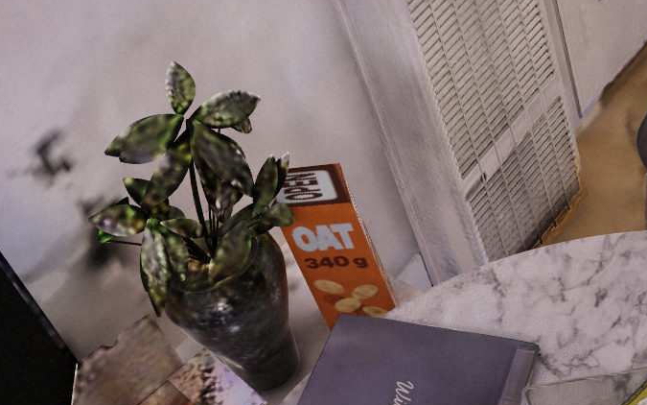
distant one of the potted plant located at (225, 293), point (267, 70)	point (267, 70)
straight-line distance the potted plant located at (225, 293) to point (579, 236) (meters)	1.26
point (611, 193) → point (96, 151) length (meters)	1.30
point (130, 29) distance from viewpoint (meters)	2.01
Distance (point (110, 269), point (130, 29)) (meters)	0.39
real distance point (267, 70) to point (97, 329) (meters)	0.52
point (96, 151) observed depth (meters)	2.03
